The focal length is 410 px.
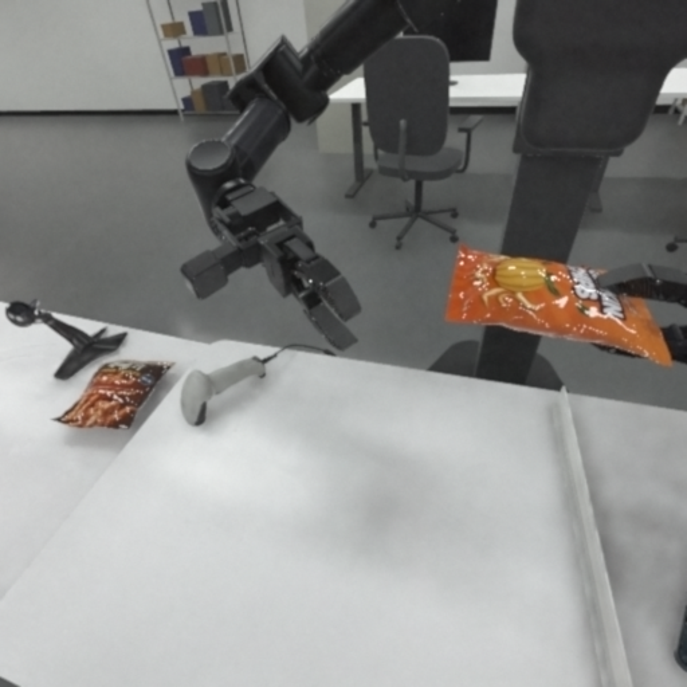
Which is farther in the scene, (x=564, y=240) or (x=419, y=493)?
(x=564, y=240)

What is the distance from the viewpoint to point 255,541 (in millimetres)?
571

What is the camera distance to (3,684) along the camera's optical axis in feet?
3.581

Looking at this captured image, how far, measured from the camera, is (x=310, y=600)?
0.512 meters

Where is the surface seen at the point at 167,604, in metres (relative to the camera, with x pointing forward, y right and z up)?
(0.520, -0.223, -0.330)

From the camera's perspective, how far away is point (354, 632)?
0.483 meters

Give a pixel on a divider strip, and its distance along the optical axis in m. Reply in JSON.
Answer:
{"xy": [601, 592], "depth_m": 0.471}

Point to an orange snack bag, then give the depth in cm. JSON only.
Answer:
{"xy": [491, 282], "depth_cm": 44.6}

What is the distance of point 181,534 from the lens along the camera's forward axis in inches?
23.08

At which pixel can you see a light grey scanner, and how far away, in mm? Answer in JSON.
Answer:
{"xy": [236, 372], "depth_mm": 752}

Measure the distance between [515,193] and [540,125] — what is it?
0.795 feet

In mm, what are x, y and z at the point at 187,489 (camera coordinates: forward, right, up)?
(640, -243, -227)

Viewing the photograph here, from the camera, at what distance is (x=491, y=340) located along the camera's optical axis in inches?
45.58

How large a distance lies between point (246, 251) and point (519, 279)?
0.341 metres

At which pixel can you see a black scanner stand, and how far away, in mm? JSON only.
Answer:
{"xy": [89, 350], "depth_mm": 950}

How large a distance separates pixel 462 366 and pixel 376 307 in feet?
2.811

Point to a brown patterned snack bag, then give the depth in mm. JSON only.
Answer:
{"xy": [110, 383], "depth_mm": 804}

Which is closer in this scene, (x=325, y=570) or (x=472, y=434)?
(x=325, y=570)

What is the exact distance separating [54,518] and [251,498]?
337mm

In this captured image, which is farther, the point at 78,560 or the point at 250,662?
the point at 78,560

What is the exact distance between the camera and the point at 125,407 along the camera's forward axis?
764 mm

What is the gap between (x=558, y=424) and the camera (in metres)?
0.676
